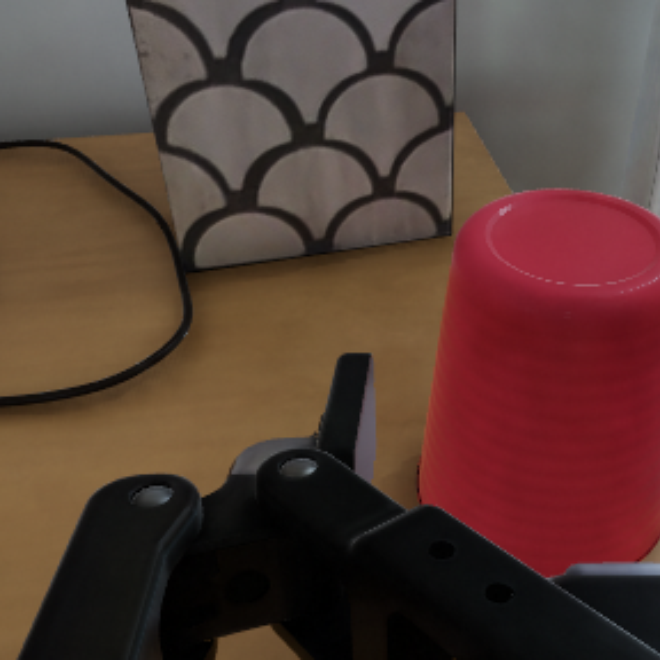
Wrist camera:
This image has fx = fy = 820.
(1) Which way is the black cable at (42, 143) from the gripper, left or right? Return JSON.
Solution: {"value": "left"}
